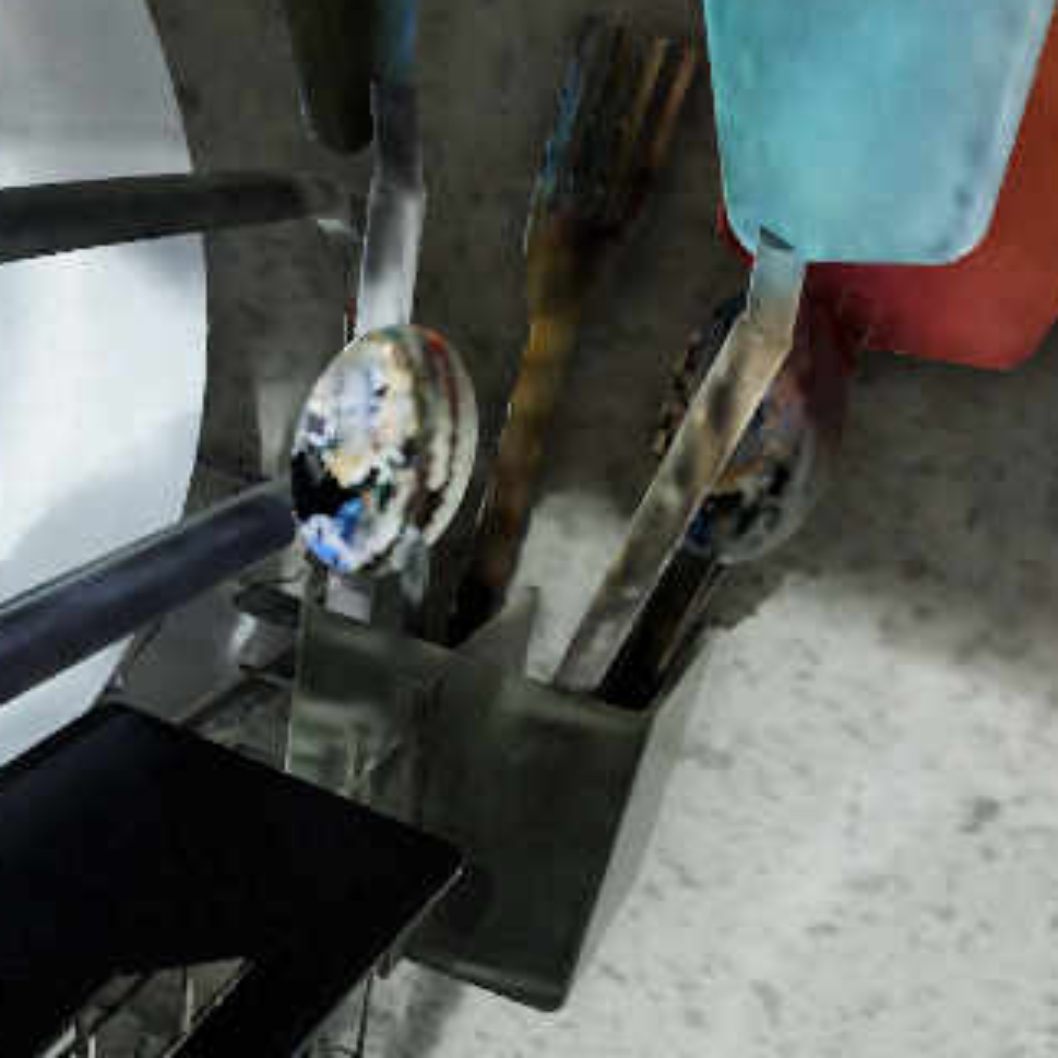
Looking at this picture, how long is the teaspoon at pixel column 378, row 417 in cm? 5.5 cm
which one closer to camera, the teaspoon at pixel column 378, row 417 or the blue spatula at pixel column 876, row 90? the blue spatula
